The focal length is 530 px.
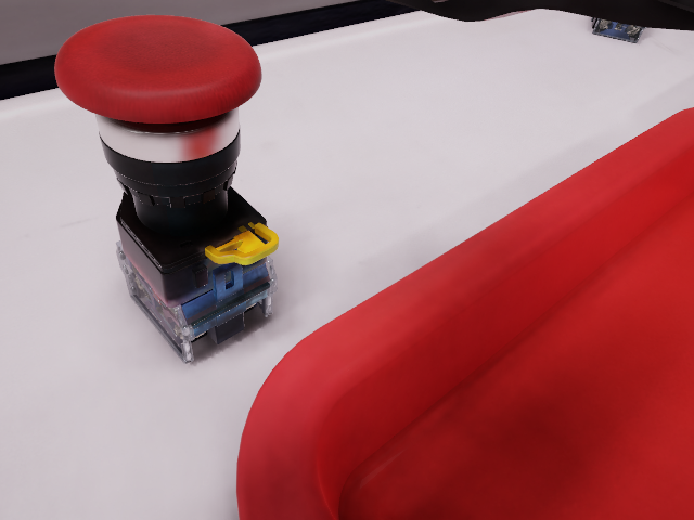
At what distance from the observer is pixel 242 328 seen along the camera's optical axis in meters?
0.148

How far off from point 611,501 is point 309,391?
0.078 meters

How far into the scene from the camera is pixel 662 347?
0.517 feet

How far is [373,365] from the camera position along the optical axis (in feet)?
0.359

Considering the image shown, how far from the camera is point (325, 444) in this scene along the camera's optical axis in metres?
0.103

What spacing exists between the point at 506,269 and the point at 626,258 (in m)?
0.077

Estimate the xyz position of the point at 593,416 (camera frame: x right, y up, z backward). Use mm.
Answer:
(65, -41, -138)

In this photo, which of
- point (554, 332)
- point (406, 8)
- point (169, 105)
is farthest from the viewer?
point (406, 8)

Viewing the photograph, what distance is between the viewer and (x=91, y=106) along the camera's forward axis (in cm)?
9.0

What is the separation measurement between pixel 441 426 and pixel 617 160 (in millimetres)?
110

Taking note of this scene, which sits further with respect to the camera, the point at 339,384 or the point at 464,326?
the point at 464,326

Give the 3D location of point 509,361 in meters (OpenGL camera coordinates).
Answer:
(0.046, -0.029, -0.147)

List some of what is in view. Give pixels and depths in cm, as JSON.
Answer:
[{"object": "red button", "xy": [174, 263], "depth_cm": 11.5}]

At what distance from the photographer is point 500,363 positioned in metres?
0.146

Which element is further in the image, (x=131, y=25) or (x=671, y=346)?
(x=671, y=346)

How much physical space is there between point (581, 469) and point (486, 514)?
0.093 feet

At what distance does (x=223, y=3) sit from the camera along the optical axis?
0.273 m

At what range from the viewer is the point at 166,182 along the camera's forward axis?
106 millimetres
